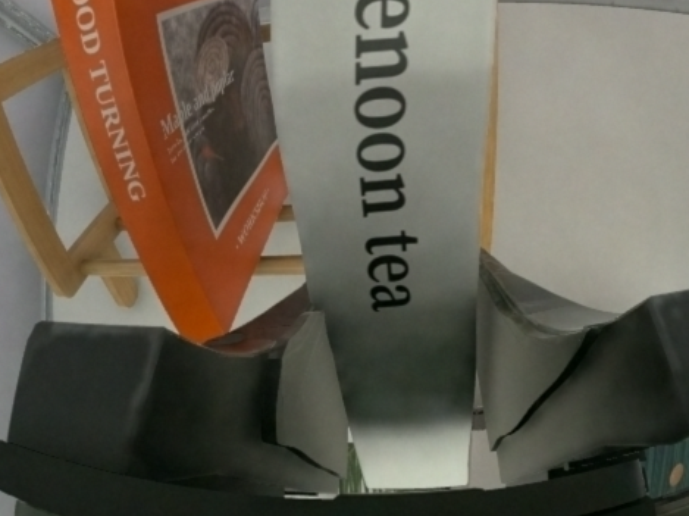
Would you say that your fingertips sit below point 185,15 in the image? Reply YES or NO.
YES.
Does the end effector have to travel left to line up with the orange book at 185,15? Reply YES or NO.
YES.
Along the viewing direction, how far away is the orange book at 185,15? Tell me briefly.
About 7.9 in.
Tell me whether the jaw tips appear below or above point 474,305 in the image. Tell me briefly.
In the image, the jaw tips are above point 474,305.
